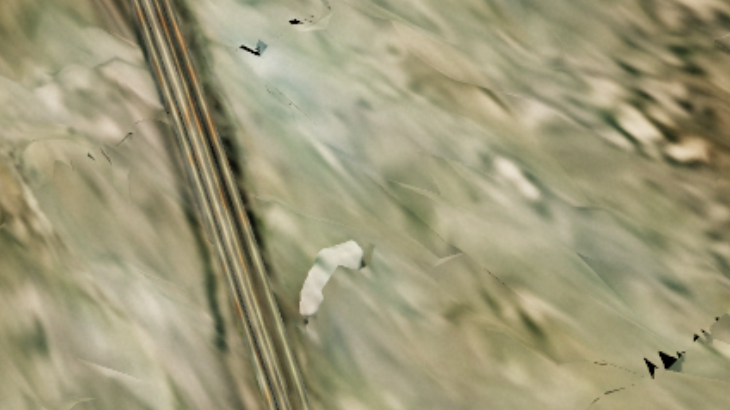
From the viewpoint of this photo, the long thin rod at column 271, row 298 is 2.5 metres away.
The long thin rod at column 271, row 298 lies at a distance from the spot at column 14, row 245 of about 0.2 metres.
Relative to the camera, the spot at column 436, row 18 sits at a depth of 2.7 metres.
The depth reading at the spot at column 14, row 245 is 2.5 metres.
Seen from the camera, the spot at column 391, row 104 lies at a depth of 2.7 metres.
